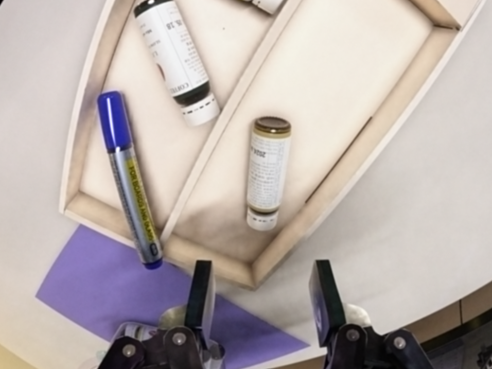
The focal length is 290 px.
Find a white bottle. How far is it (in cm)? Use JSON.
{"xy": [264, 152], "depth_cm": 16.6}
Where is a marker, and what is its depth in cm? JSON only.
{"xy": [143, 219], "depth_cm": 18.4}
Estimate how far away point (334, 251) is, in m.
0.249
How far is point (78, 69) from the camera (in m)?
0.161
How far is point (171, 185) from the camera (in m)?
0.209
